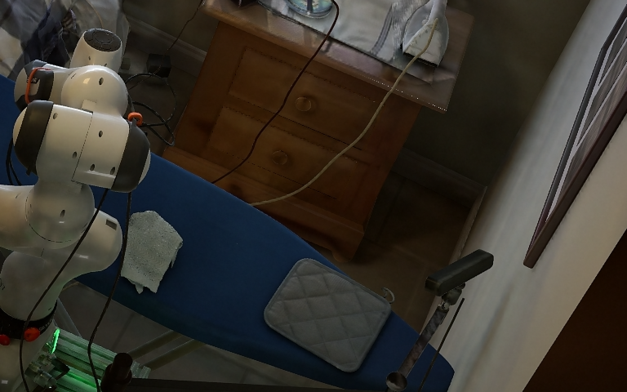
i need the depth for the white towel at 149,248
3.71 metres
i need the depth for the spot at 409,314
5.11 metres
i need the depth for the spot at 611,74
3.41 metres
i need the depth for the spot at 231,147
5.00 metres
i need the depth for the spot at 320,317
3.75 metres
i need the depth for the spot at 350,60
4.69 metres
The spot at 108,331 — depth?
4.76 metres
I want to know how far the spot at 26,91 is from the camera.
3.31 metres
